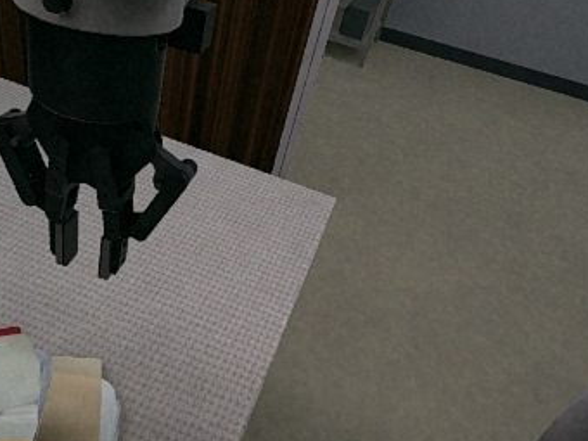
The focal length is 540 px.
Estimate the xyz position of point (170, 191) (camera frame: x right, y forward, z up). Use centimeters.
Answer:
(-7.6, 32.3, 1.7)

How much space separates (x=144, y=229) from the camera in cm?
33.8

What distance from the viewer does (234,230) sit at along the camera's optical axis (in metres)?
0.74

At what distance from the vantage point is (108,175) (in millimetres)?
317

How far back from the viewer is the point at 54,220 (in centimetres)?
34.5

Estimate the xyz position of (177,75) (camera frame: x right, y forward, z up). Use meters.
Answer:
(-0.293, 1.341, 0.351)

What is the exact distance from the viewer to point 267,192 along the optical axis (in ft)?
2.72

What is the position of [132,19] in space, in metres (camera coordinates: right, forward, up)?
(-0.078, 0.258, 0.094)

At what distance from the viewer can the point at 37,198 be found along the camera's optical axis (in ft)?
1.12

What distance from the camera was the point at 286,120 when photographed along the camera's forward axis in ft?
4.83

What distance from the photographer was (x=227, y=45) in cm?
132.3

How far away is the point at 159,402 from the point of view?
1.681 feet
